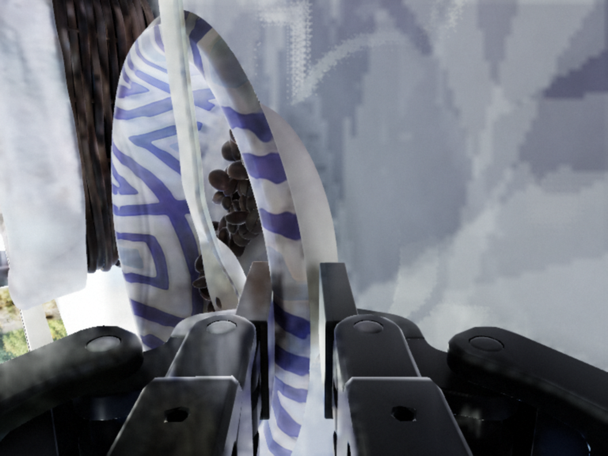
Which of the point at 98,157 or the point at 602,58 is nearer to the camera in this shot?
the point at 602,58

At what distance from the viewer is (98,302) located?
57.5cm

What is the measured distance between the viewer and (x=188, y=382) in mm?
61

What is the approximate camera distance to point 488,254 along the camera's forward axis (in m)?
0.113

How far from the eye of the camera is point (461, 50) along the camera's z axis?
11.1cm

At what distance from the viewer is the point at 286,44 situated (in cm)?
16.8

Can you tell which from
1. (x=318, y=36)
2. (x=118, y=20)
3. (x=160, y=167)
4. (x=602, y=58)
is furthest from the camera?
(x=118, y=20)

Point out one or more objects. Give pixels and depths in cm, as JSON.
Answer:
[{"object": "spoon", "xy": [216, 269], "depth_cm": 19.8}]

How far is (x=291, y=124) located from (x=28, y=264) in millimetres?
171

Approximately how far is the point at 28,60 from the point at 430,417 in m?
0.243

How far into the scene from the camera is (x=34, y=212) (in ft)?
0.818

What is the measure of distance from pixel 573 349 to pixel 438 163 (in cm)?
5.1

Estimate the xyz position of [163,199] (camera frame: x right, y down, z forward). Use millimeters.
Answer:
(-62, -12, 216)

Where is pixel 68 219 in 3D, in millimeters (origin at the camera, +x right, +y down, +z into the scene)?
(-126, -4, 260)

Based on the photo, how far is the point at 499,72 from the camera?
0.104 meters

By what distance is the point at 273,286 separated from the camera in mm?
107

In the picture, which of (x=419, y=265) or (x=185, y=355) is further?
(x=419, y=265)

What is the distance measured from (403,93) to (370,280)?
57 mm
